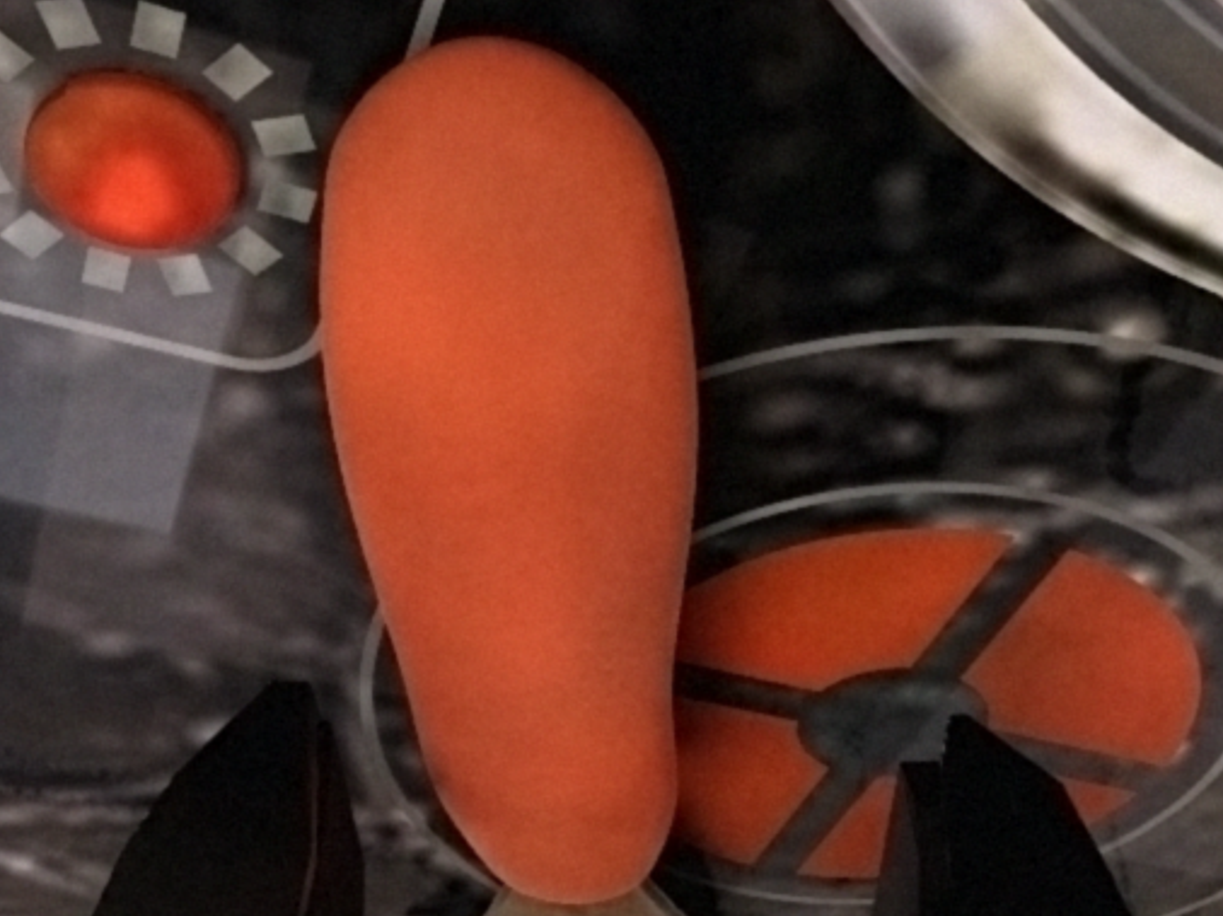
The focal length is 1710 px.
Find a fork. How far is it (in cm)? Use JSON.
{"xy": [537, 361], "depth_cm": 9.8}
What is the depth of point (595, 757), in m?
0.120
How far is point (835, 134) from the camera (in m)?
0.102
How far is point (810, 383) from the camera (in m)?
0.117
